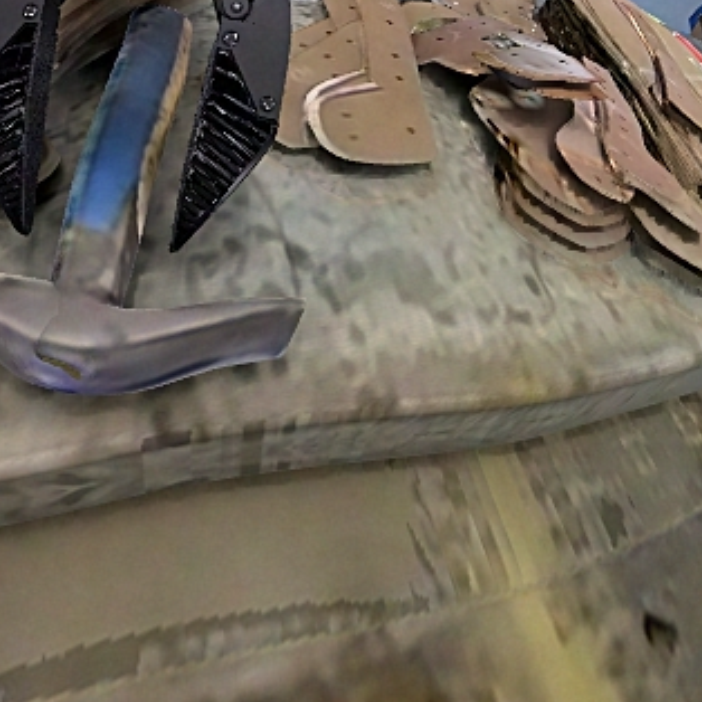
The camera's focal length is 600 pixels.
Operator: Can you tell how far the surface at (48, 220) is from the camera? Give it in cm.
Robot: 20.2 cm, roughly.
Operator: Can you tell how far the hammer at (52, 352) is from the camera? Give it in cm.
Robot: 14.9 cm, roughly.
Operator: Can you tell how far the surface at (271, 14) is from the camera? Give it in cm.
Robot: 16.8 cm, roughly.
